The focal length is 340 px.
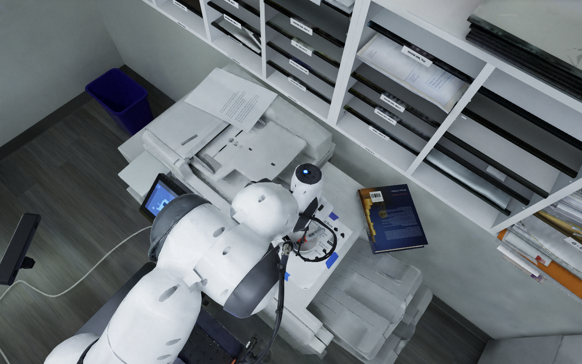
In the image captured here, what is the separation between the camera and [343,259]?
129.0 centimetres

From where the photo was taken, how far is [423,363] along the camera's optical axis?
194.5cm

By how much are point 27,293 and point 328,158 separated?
1996 millimetres

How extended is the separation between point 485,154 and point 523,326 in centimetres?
140.1

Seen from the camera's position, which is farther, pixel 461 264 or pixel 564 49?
pixel 461 264

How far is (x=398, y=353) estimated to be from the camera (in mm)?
1134

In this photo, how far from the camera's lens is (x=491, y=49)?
541 mm

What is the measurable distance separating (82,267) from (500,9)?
7.892ft

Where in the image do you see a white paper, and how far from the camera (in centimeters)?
(225,90), 131.4 centimeters

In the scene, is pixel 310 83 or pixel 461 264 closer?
pixel 310 83

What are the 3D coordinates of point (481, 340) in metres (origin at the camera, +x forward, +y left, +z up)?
(2.015, -1.136, -0.944)

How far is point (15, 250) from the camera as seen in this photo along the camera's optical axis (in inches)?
31.33

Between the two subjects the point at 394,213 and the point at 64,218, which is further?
the point at 64,218

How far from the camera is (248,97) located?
1.306m

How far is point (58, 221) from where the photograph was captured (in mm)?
2238

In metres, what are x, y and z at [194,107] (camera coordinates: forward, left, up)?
(1.275, 0.365, 0.281)

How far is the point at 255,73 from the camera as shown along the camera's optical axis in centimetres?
104.2

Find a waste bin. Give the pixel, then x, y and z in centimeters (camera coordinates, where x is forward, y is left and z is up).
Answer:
(130, 117), at (229.6, 109.0, 43.8)

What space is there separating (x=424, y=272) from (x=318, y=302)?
965 mm
